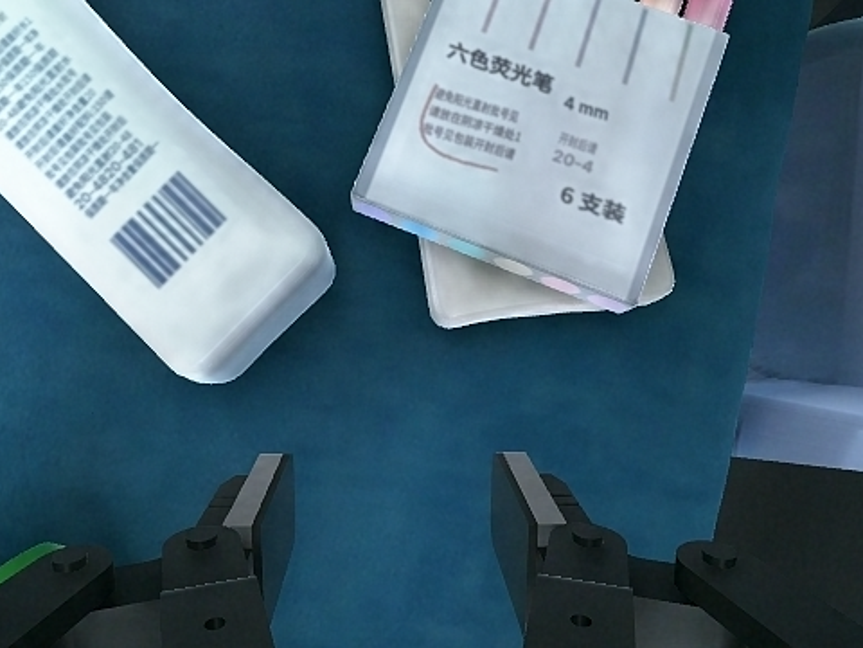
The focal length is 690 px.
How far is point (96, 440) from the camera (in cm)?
24.0
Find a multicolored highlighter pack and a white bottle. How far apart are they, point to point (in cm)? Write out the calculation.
Multicolored highlighter pack: pixel (578, 157), depth ≈ 21.7 cm
White bottle: pixel (126, 233), depth ≈ 20.6 cm
Gap in the image plane ≈ 13.9 cm
Depth gap = 21.7 - 20.6 = 1.1 cm
Total distance = √(gap in the image plane² + depth gap²) = √(13.9² + 1.1²) = 13.9 cm
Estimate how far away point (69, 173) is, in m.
0.208
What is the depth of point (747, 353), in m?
0.248
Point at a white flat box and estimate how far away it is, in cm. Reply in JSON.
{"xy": [507, 296], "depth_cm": 22.7}
